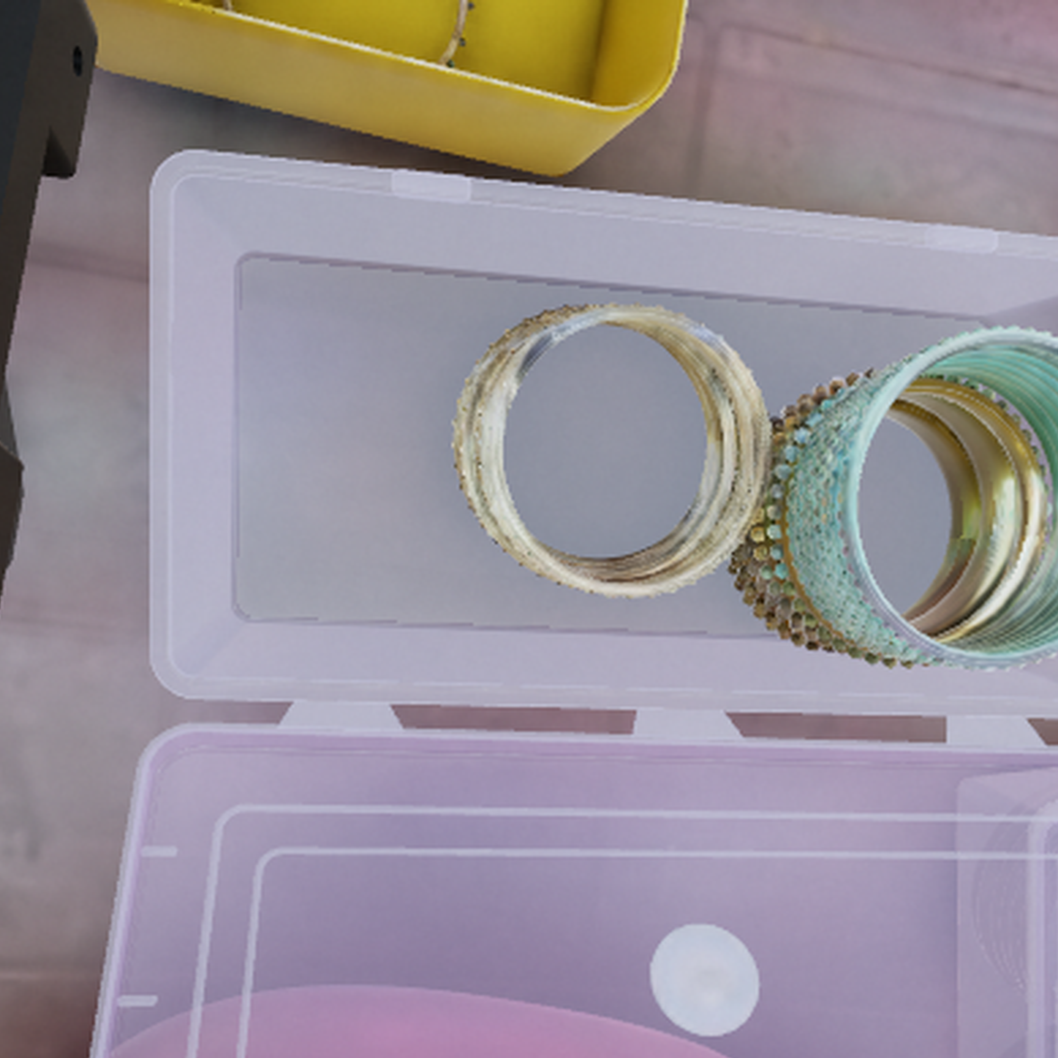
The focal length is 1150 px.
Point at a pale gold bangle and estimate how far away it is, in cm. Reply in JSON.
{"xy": [716, 390], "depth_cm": 26.6}
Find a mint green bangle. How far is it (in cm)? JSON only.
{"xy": [1040, 651], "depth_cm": 23.5}
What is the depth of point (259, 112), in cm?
26.5
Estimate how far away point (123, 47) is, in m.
0.228
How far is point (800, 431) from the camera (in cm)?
25.7
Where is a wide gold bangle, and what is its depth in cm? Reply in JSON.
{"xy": [996, 512], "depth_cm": 28.1}
